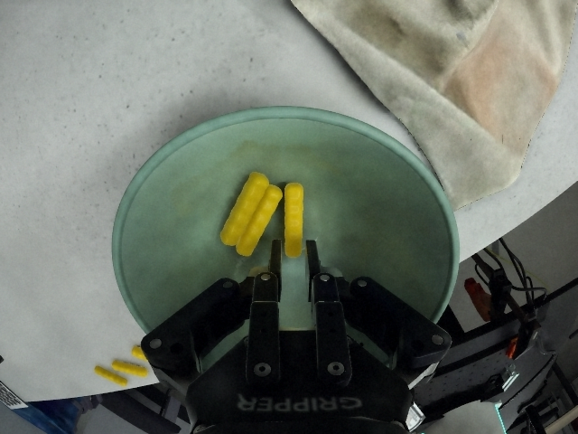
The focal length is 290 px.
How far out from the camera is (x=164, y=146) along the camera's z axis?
0.093 metres

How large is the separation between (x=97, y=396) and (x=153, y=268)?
149.0 cm

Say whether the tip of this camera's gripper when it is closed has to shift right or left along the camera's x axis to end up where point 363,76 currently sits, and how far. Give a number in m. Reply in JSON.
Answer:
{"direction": "right", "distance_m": 0.040}

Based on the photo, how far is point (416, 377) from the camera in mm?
94

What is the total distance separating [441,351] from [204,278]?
149 millimetres

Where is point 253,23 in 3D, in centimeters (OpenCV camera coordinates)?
(-2.2, -11.8, 14.7)

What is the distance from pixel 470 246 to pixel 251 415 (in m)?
0.222

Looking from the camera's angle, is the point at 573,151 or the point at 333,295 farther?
the point at 573,151

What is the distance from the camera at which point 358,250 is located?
191 mm

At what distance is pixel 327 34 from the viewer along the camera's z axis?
143 mm

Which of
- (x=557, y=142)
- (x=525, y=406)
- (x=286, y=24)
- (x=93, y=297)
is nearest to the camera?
(x=286, y=24)

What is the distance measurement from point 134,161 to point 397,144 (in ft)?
0.583

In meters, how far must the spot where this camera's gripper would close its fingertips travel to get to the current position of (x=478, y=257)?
0.420

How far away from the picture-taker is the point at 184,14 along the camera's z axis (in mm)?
142

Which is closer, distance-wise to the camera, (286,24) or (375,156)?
(375,156)

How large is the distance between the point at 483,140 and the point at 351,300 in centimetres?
13.2

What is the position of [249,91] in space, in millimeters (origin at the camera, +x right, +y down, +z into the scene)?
(-24, -78, 166)

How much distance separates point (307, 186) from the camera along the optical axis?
0.184 meters

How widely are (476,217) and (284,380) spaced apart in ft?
0.657

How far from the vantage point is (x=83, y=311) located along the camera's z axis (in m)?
0.259

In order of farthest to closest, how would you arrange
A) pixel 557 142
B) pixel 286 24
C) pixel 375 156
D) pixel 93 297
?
pixel 93 297 → pixel 557 142 → pixel 286 24 → pixel 375 156

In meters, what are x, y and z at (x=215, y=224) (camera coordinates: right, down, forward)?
(-0.049, 0.005, 0.187)

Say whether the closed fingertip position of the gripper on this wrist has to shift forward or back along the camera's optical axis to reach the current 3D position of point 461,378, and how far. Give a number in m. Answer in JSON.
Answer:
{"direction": "forward", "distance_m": 0.172}

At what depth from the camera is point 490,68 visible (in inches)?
5.66

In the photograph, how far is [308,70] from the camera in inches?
6.31

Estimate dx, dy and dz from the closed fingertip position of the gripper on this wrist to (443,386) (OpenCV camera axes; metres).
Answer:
(0.252, 0.256, 0.180)
